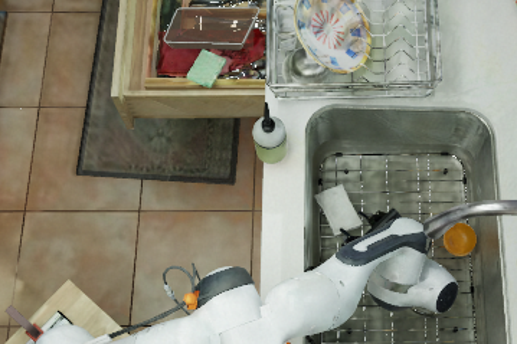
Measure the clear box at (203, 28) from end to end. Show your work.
Real size ≈ 19.9 cm
Edge pixels: (168, 28), (251, 28)
Apparent size = 251 - 168 = 83 px
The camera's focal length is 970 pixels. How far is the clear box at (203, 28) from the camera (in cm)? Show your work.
Depth = focal length × real size / apparent size = 970 × 19.9 / 83 = 232.6 cm
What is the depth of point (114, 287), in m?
2.899
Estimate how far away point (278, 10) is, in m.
2.132
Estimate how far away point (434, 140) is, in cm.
232.2
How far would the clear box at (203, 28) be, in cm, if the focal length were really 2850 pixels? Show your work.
Depth = focal length × real size / apparent size = 2850 × 19.9 / 83 = 683.3 cm
